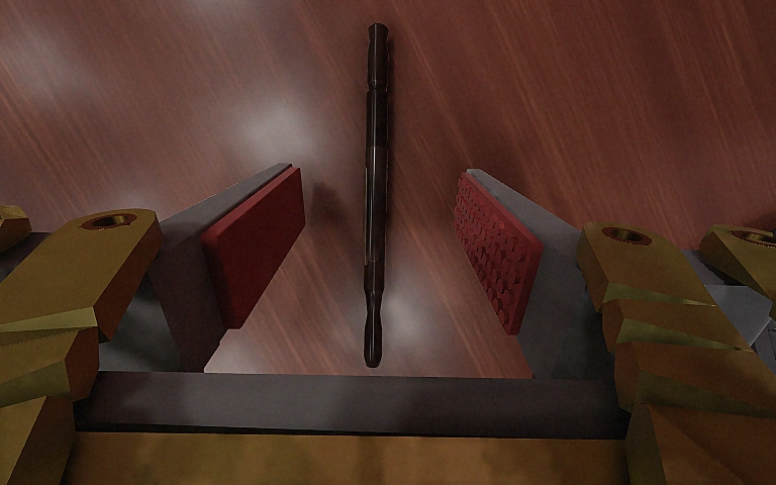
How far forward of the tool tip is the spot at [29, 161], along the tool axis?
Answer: 0.8 inches
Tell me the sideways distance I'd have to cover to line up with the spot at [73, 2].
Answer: left 4.6 inches
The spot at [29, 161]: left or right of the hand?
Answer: left
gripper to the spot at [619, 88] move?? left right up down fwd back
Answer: right 3.8 inches; up 1.4 inches; forward 1.2 inches
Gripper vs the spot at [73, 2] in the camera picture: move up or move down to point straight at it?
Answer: up
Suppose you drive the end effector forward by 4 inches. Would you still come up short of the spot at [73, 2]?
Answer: no
